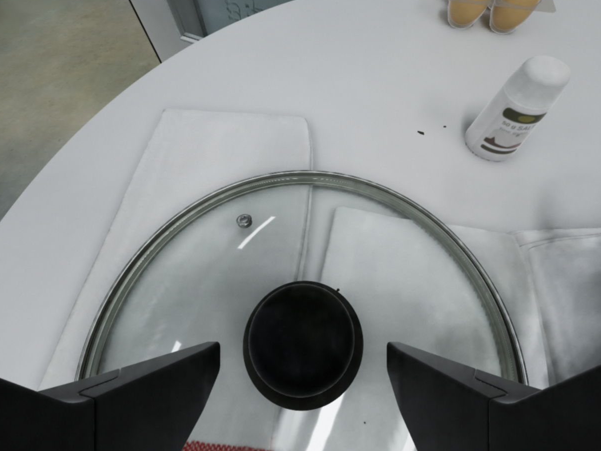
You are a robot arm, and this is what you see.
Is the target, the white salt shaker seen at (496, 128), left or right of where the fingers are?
right
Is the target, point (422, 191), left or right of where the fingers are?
right
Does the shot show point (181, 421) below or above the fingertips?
below
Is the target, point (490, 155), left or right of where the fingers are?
right
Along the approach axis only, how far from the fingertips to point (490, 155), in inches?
5.2 in
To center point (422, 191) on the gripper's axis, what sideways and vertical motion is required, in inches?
right 3.6 in / up 3.1 in
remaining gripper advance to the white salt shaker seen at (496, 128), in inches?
4.5 in
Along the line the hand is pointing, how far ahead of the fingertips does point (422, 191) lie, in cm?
12.3 cm
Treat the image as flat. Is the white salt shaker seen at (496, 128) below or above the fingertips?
above
